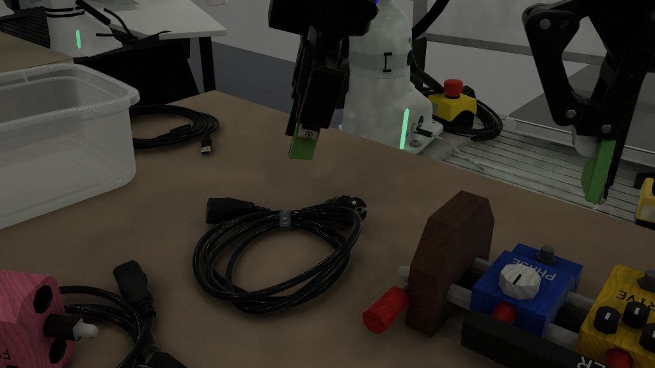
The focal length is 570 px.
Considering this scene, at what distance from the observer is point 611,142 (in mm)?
289

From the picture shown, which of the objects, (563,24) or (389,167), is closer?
(563,24)

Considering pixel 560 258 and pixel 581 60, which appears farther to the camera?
pixel 581 60

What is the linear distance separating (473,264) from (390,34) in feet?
1.89

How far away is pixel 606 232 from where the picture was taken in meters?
0.58

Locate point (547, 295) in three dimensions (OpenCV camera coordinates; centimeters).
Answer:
(15.8, 8.0, 40.8)

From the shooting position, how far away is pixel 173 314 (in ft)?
1.55

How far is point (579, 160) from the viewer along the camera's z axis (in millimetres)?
1079

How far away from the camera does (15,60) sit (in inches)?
62.71

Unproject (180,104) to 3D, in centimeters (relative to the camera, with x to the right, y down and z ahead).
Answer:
(-24.3, -13.1, 93.8)

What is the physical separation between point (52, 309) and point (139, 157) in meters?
0.38

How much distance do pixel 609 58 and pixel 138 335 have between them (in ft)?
1.22

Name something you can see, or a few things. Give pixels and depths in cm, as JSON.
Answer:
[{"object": "black power cable coil", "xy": [231, 208], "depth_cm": 58.6}, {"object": "thin black cable coil", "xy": [177, 133], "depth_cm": 79.9}]

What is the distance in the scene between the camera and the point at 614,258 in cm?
54.2

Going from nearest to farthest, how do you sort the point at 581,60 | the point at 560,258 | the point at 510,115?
the point at 560,258, the point at 510,115, the point at 581,60

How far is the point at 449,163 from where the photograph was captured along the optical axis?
3.507 feet

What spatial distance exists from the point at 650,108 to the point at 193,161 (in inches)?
37.75

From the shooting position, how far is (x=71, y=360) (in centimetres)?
42.5
